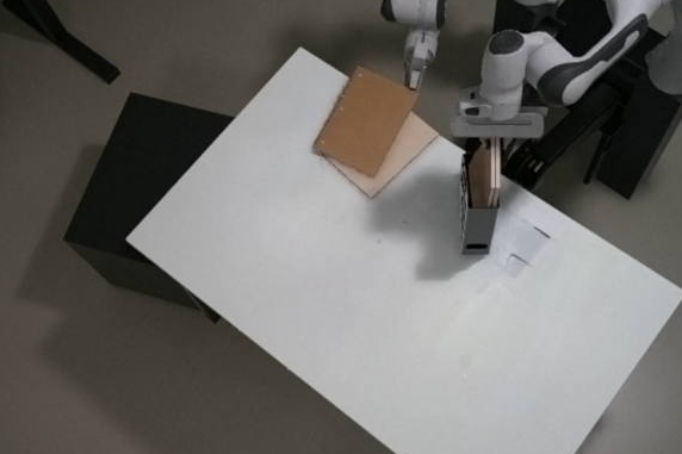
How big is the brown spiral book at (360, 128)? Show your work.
Real size ≈ 26.8 cm
Endpoints: (342, 163), (388, 79)
Size in pixels = √((388 - 342)² + (163 - 79)²) = 96 px
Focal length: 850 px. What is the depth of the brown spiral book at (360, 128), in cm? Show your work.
Depth = focal length × real size / size in pixels = 850 × 26.8 / 96 = 237.3 cm
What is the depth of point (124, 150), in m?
2.78
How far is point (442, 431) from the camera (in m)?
2.06
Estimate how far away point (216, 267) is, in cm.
228.4
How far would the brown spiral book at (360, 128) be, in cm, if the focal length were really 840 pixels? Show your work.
Depth = focal length × real size / size in pixels = 840 × 26.8 / 96 = 234.5 cm
